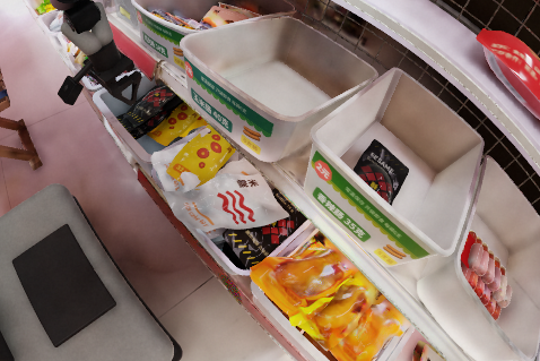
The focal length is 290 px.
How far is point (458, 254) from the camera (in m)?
0.255
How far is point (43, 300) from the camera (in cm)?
41.9
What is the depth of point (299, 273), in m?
0.432
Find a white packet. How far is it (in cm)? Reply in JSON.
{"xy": [245, 196], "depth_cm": 49.1}
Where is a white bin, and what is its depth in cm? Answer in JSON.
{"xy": [279, 69], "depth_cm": 52.3}
